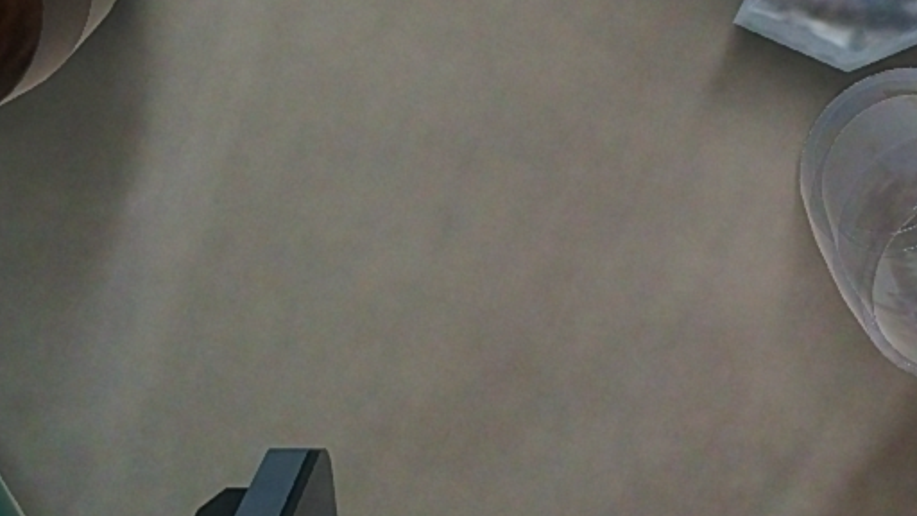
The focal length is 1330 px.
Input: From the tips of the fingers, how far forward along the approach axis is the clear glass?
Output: ~110 mm
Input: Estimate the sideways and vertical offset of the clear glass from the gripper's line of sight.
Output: 51 mm right; 0 mm up
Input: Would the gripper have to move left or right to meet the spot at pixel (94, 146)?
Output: left
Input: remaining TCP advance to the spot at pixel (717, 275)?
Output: ~179 mm
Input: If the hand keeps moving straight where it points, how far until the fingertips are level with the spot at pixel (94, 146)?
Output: ~163 mm
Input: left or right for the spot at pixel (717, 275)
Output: right
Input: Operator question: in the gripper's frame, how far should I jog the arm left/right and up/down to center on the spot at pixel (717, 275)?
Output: 19 mm right; 41 mm down
